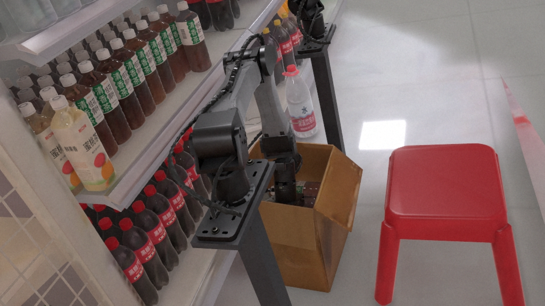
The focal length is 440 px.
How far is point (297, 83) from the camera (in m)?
1.708
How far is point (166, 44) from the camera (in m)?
1.200
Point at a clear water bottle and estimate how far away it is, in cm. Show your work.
Pixel: (292, 95)
Endpoints: (292, 72), (307, 137)
Span in pixels = √((307 - 292)² + (137 - 72)²) = 67 px
Real span ≈ 28.5 cm
Depth = focal length · real span / span in pixels = 440 · 28.5 / 67 = 187.2 cm
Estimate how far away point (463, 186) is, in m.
0.993
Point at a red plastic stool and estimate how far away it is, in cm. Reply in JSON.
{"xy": [419, 200], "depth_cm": 99.0}
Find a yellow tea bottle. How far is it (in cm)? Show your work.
Pixel: (100, 176)
Endpoints: (61, 108), (107, 189)
Span in pixels = √((107 - 61)² + (189 - 108)²) = 93 px
Real span ≈ 18.4 cm
Depth = focal length · real span / span in pixels = 440 · 18.4 / 93 = 87.1 cm
